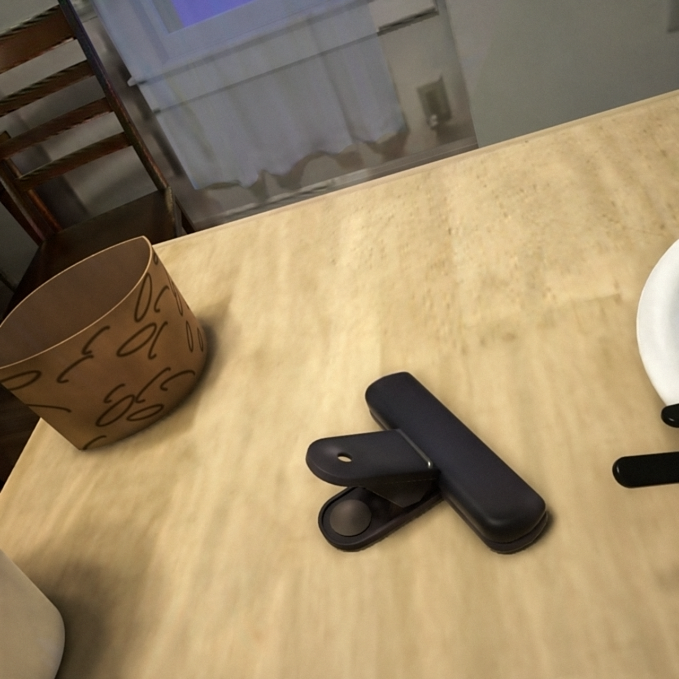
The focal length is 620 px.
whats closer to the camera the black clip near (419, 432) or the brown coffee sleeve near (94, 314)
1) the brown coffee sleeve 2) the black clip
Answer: 2
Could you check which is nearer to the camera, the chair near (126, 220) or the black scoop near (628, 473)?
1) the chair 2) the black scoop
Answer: 2
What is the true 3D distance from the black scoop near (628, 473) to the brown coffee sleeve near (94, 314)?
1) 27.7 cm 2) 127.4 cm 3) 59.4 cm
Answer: 1
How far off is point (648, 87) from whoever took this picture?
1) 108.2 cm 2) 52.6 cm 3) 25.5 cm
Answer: 1
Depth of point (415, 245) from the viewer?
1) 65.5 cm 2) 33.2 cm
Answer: 2
